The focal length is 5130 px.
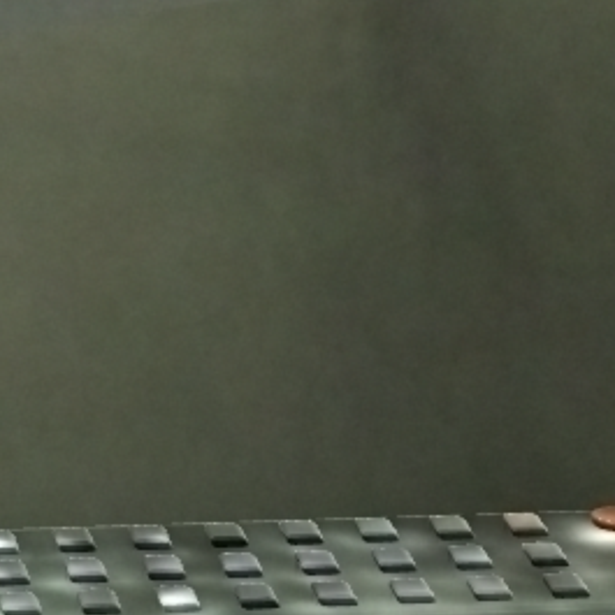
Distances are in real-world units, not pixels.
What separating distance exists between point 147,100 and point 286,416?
0.609ft

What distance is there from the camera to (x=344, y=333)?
2.744 ft

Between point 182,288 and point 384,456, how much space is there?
0.09 metres

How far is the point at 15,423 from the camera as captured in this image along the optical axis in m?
0.79

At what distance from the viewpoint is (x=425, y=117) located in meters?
0.96

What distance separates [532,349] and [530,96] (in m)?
0.15

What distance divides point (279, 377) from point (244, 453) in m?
0.04

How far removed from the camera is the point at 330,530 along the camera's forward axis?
27.15 inches

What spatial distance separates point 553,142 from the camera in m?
0.94

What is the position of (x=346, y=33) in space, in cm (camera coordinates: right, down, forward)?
(0.8, -5.4, 101.9)

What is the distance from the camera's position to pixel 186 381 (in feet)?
2.67

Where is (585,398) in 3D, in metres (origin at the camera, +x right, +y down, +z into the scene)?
(0.044, 0.014, 0.805)

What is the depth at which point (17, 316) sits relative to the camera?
0.84 metres

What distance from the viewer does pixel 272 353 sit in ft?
2.71

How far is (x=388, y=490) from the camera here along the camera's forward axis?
2.507 ft

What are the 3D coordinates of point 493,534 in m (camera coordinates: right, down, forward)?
(0.025, 0.031, 0.690)
